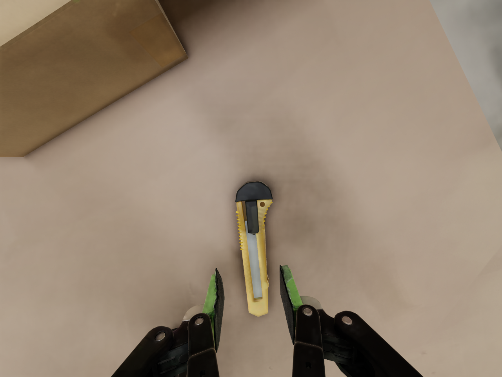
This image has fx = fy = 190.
What direction, left or right, puts the gripper in line with the point at (479, 236)?
Answer:
right
To point directly at the yellow box cutter at (254, 238), which way does the arm need to shift in the wrist camera view, upward or downward?
Answer:
up
Relative to the claw's center line in the wrist camera, how far up or down is the point at (479, 236), in mm? Leave out the unit. Use signs: + is down.
Answer:
-10
How much more forward travel do the fingers need to be level with the yellow box cutter at (254, 238), in mm? Leave out the unit.
Answer:
45
need to line up on the point at (378, 331), how much each way
Give it in mm. Leave out the unit. Use signs: + is right and down.
Answer:
(153, 110)
my fingertips and the point at (29, 255): how far apart, in mm? Leave out the unit.
Answer:
238
Could you tell me how far to the left or right the yellow box cutter at (254, 238) is from the fingers, in mm? Leave out the unit. Count right as positive.
Answer:
4
